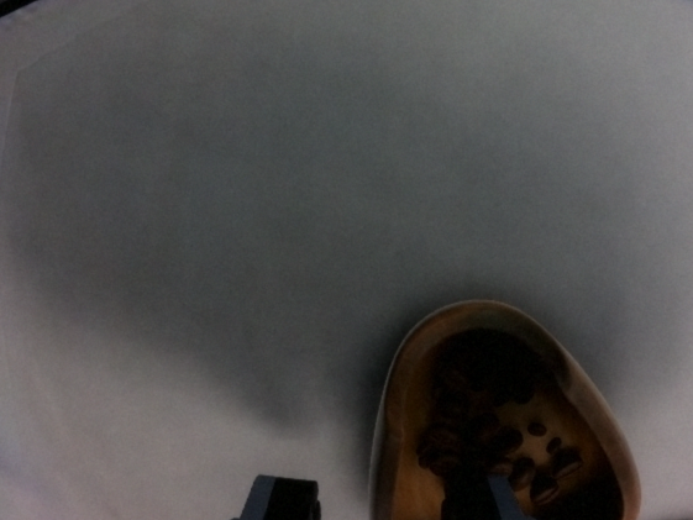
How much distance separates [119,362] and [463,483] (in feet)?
0.374

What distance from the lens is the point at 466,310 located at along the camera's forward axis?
0.072 m

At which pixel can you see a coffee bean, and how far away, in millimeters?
(453, 402), 85 millimeters

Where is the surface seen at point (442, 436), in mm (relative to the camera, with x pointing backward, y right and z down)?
(-86, 23, 44)

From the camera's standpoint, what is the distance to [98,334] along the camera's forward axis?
115mm

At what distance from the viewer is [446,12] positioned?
0.253ft

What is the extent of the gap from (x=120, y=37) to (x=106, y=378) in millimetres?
117

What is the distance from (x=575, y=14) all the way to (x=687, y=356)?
10.5cm

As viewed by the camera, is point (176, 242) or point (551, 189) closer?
point (551, 189)

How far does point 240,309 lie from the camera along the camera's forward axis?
10.1cm

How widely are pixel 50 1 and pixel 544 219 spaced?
0.636 feet

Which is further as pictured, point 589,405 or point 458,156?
point 458,156

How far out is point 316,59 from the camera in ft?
0.279

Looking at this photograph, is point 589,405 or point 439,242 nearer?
point 589,405

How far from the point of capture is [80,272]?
112 mm

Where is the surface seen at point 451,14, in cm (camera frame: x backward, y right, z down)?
(-7.7, 2.5, -6.0)

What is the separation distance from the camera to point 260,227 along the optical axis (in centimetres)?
9.6

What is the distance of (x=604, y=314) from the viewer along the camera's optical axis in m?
0.084
